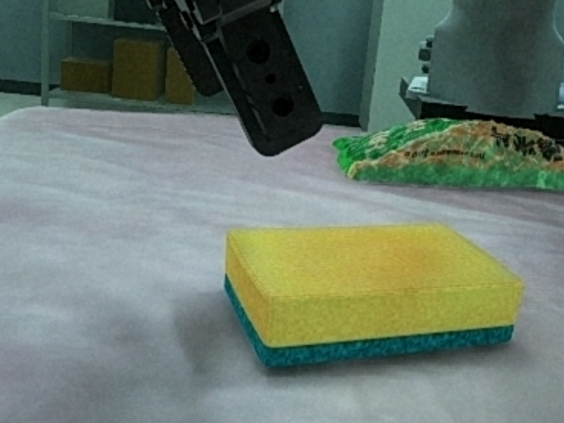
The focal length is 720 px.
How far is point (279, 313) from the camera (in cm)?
23.9
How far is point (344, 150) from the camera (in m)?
0.536
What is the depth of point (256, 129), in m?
0.203
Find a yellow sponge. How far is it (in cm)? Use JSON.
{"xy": [350, 304], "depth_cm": 24.9}
